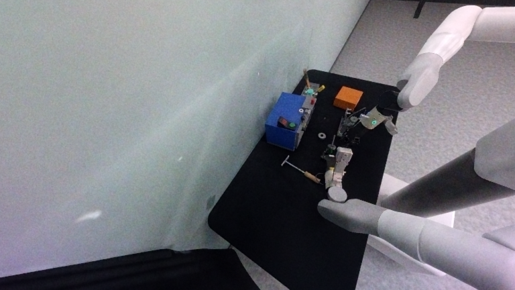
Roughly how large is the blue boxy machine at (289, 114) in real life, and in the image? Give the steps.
Physical size ≈ 28.0 cm
Endpoints: (277, 146), (297, 95)
Size in pixels = √((297 - 277)² + (146 - 95)²) = 55 px
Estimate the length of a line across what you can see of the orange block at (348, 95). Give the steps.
Physical size ≈ 12.9 cm
Endpoints: (344, 109), (351, 88)
Size in pixels = √((351 - 344)² + (109 - 88)²) = 22 px
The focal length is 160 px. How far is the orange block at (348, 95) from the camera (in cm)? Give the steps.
Distance from the camera = focal length × physical size / size in pixels = 160 × 12.9 / 22 = 93.8 cm
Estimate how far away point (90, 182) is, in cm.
29.2
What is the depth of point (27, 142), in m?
0.213
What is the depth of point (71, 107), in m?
0.236
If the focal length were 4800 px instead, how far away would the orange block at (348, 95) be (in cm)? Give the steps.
Distance from the camera = focal length × physical size / size in pixels = 4800 × 12.9 / 22 = 2814.5 cm
